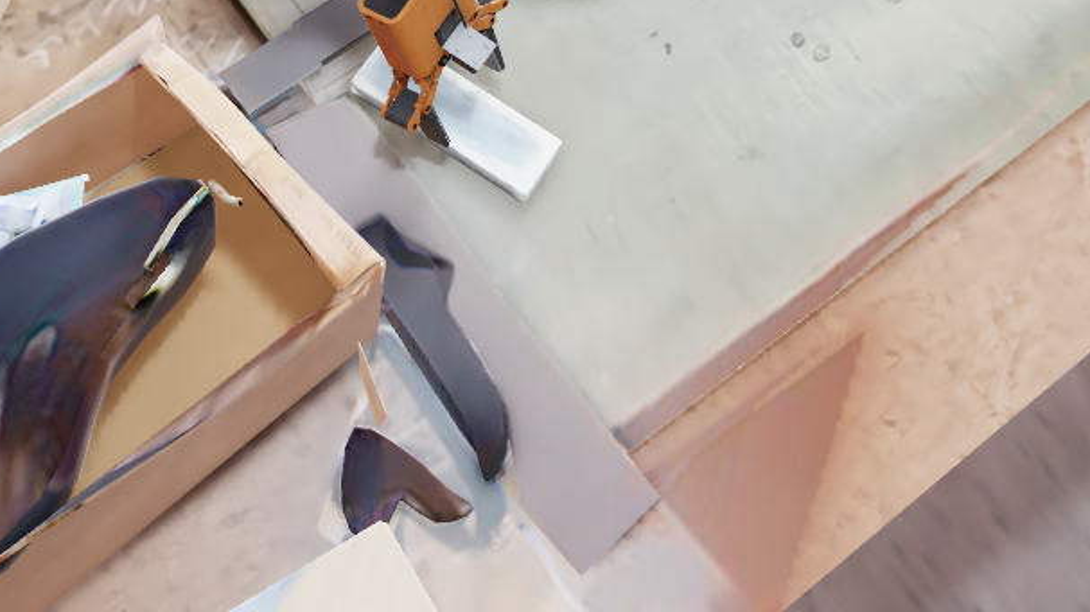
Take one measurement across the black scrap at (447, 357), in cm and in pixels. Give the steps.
Actual size ≈ 23.4 cm
Edges: (377, 221), (504, 467)
Apparent size = √((504 - 377)² + (467 - 221)²) = 277 px
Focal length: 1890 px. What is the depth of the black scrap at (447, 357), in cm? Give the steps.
Distance from the camera = focal length × actual size / apparent size = 1890 × 23.4 / 277 = 159.7 cm
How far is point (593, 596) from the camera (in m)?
1.546
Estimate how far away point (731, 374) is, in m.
1.633
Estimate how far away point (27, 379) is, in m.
1.307
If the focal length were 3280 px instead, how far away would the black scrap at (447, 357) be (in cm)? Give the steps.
Distance from the camera = focal length × actual size / apparent size = 3280 × 23.4 / 277 = 277.1 cm
